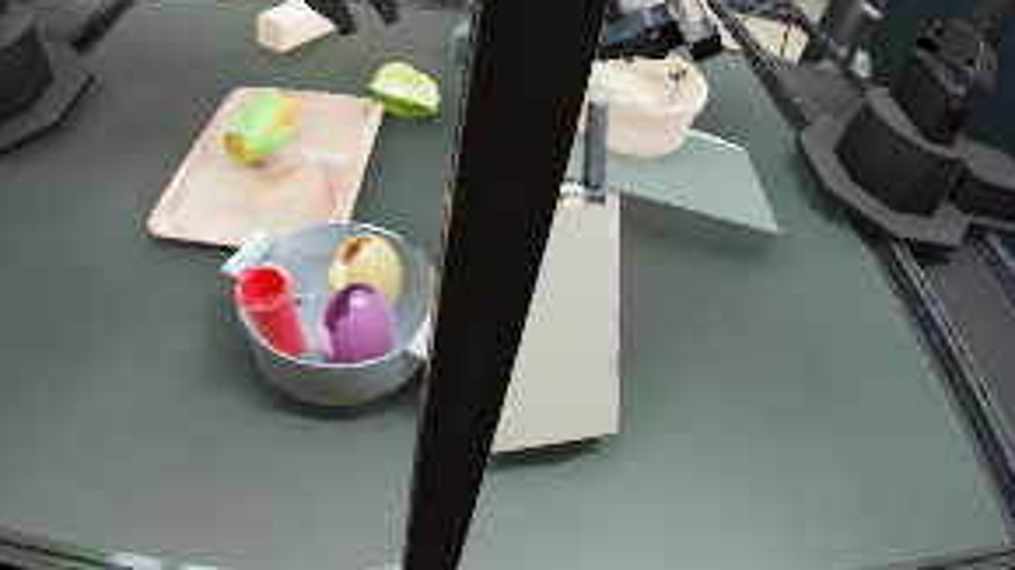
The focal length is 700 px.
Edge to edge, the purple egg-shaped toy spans 40 millimeters.
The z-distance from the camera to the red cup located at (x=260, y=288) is 369 millimeters.
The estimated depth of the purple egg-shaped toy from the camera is 363 millimeters.
